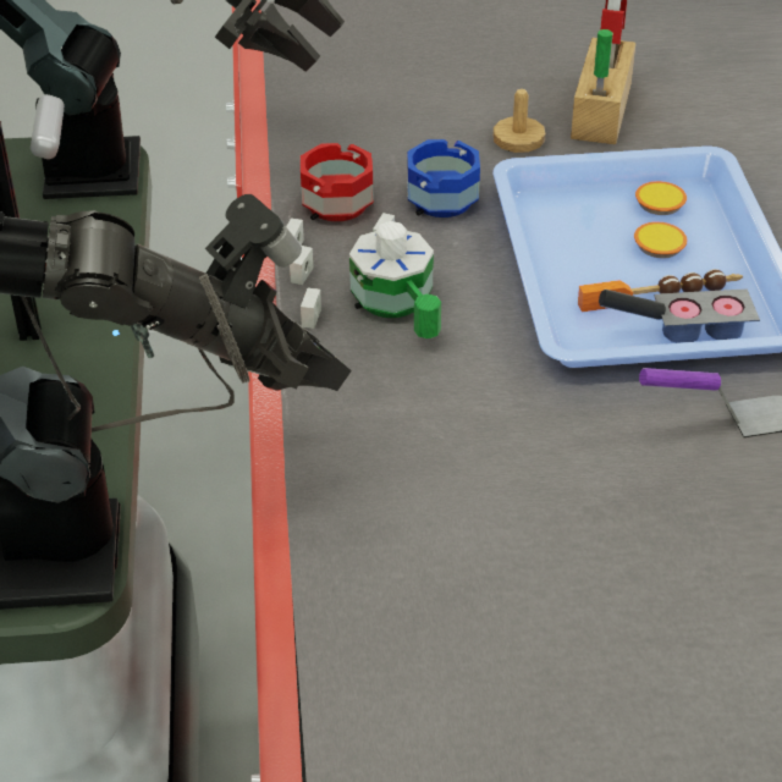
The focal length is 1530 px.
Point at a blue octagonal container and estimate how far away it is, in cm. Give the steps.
Position in the image: (436, 164)
Opposite edges: (443, 139), (443, 217)
Size in the image = 217 - 139 = 78 px
True size ~ 8.7 cm
Depth = focal length * true size / size in the image = 1530 * 8.7 / 78 = 170.7 cm
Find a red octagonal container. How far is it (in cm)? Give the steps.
Position in the image: (330, 182)
Opposite edges: (337, 143), (337, 221)
Size in the image = 221 - 143 = 78 px
True size ~ 8.7 cm
Depth = focal length * true size / size in the image = 1530 * 8.7 / 78 = 170.7 cm
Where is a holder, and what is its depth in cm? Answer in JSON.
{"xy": [606, 114], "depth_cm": 171.6}
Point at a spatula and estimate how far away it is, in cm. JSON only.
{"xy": [747, 419], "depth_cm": 139.6}
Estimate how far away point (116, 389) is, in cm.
149.3
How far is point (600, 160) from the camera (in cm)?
166.1
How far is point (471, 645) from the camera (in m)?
1.207
